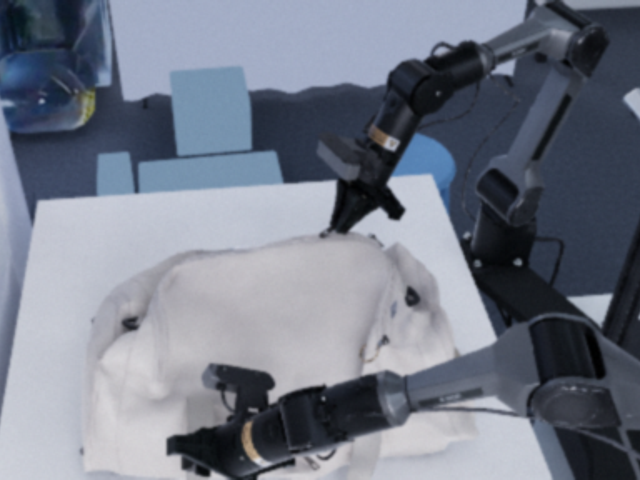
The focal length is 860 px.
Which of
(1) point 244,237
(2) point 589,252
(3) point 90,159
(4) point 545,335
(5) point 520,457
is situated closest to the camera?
(4) point 545,335

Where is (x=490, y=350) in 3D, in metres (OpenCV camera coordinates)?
(0.162, 0.105, 0.825)

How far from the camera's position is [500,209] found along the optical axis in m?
1.381

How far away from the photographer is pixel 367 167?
1.165m

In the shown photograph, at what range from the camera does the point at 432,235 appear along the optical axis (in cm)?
152.5

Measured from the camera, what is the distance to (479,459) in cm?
117.7

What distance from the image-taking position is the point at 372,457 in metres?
1.070

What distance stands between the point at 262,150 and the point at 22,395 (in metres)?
1.862

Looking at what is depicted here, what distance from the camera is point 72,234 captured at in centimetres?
150.3

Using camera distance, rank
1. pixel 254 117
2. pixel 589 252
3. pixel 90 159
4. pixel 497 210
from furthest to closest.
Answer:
pixel 254 117 → pixel 90 159 → pixel 589 252 → pixel 497 210

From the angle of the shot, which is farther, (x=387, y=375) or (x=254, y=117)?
(x=254, y=117)

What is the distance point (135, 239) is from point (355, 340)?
0.524 m

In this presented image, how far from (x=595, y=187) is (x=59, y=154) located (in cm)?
182.3

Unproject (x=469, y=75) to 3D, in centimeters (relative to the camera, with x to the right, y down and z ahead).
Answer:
(19.7, -21.7, 114.6)

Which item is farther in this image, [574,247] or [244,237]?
[574,247]

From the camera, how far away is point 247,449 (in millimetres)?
922

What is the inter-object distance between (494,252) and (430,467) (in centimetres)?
42.3

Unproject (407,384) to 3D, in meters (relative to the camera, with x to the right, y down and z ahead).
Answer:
(0.085, 0.140, 0.843)

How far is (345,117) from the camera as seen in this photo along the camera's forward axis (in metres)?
3.170

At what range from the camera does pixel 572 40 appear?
46.96 inches

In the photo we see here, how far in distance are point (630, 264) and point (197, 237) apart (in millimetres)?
723

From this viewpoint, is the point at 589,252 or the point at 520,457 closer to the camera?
the point at 520,457

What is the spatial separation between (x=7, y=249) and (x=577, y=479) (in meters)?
1.026
